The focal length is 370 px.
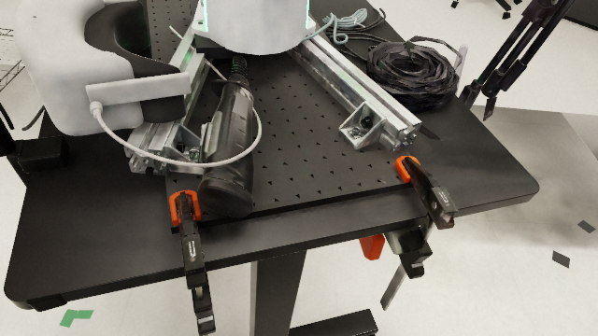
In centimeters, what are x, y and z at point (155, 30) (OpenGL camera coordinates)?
(-24.1, 23.1, -62.8)

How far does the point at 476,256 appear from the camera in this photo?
1.289 meters

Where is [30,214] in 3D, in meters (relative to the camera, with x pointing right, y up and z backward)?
(-0.272, -0.047, -0.379)

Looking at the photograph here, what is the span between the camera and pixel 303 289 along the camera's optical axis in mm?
1143

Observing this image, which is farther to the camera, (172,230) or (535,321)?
(535,321)

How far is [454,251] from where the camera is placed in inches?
50.89

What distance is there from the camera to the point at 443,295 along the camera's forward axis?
117.7 cm

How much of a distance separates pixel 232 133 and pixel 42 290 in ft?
0.734

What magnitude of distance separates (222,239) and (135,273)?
0.279ft

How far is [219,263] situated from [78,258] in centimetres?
13.1

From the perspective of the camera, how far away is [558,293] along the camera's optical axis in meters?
1.223

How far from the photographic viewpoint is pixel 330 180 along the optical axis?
1.433 ft

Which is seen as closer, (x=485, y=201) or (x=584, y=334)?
(x=485, y=201)

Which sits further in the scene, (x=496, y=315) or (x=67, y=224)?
(x=496, y=315)

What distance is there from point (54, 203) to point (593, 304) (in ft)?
4.960

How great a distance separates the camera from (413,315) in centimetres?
112.4

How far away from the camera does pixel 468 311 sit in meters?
1.150
